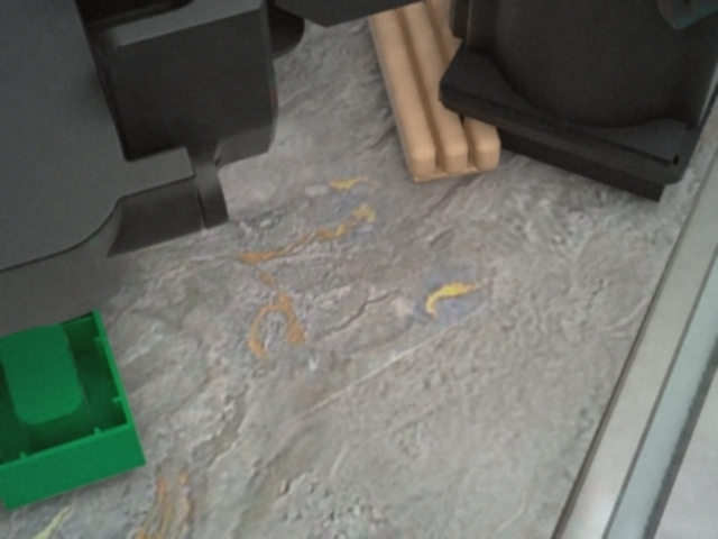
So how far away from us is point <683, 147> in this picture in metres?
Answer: approximately 0.345 m
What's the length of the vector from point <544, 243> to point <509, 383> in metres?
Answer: approximately 0.041 m
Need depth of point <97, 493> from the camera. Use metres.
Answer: approximately 0.315 m
